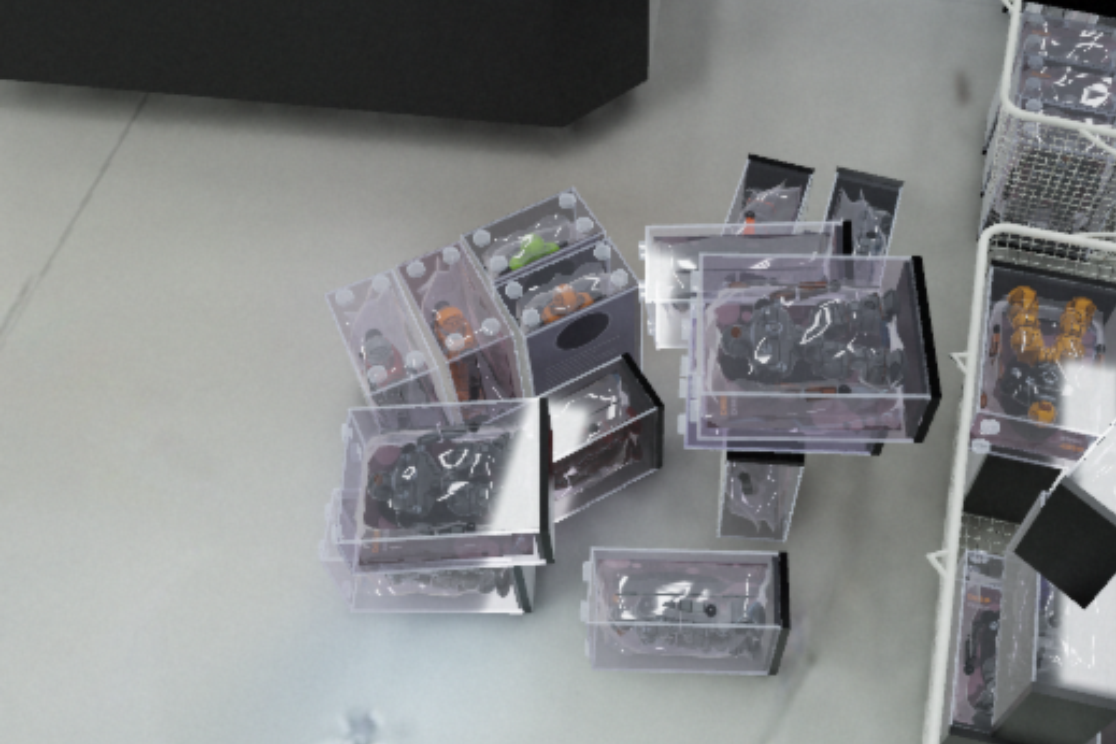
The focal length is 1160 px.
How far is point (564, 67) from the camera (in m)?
0.872
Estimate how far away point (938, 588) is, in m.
0.753
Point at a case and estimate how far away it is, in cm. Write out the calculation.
Position in the image: (856, 353)
Edges: (696, 348), (935, 348)
Apparent size = 935 - 696 = 239 px
Actual size: about 11.7 cm
Distance = focal length * actual size / apparent size = 1160 * 11.7 / 239 = 56.8 cm
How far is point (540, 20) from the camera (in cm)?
83.0
